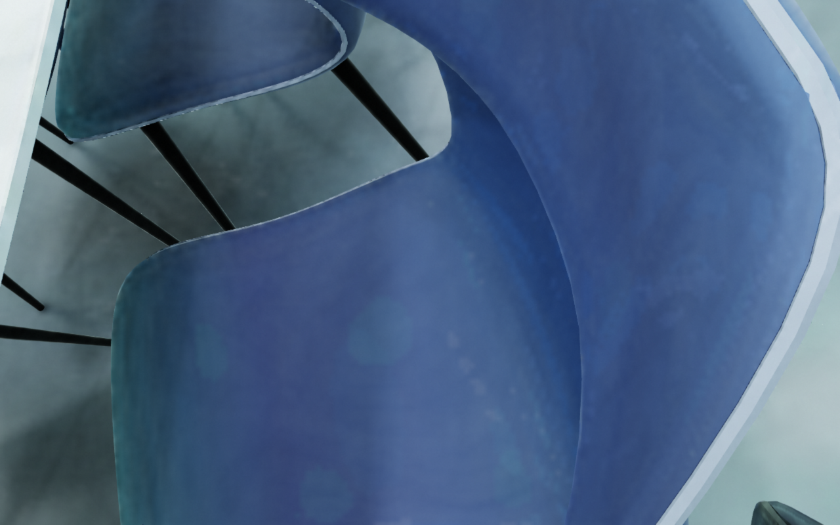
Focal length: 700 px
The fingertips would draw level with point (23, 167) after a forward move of 11.8 in.
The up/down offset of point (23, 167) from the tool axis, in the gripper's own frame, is 0.9 in down.
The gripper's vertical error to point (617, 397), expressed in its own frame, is 3.0 in down.
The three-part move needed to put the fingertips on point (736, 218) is 3.3 in to the right, 0.4 in up and 4.3 in forward.
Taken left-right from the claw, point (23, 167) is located 8.6 in to the left.
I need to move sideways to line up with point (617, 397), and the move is 2.9 in to the right.
